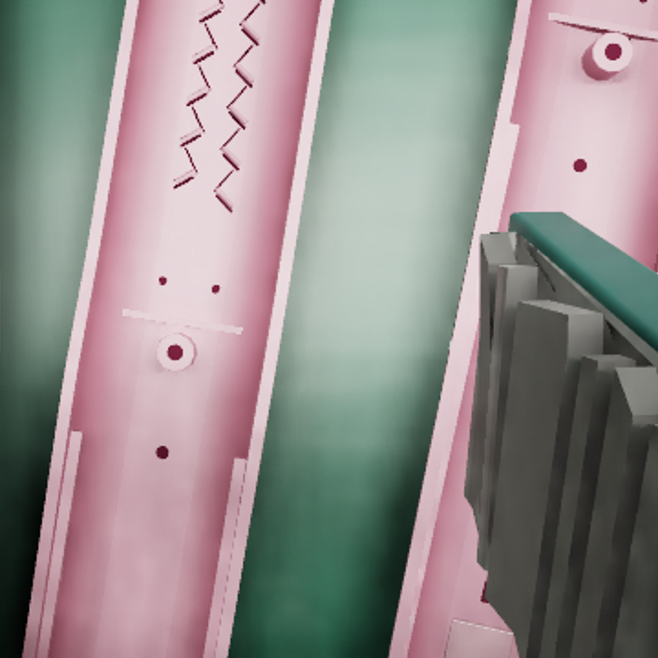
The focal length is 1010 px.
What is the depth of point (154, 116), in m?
0.15
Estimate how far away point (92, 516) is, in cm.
14.7
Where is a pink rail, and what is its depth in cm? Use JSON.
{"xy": [196, 428], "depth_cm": 14.8}
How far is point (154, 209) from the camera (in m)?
0.15
